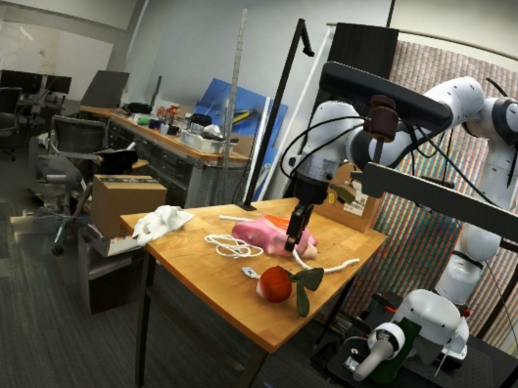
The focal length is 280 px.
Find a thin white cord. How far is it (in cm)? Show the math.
Pixel: (232, 238)
Endpoints: (205, 237), (253, 257)
Apparent span = √((253 − 205)² + (257 − 237)²) = 52 px
Physical span ≈ 15.8 cm
Distance = focal length × physical span ÷ apparent span = 280 × 15.8 ÷ 52 = 85.1 cm
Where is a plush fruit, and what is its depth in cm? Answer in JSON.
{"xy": [278, 280], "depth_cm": 58.4}
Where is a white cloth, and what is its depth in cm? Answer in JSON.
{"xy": [166, 216], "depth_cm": 78.2}
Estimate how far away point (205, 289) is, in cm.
58.3
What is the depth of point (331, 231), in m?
1.26
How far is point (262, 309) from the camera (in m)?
0.57
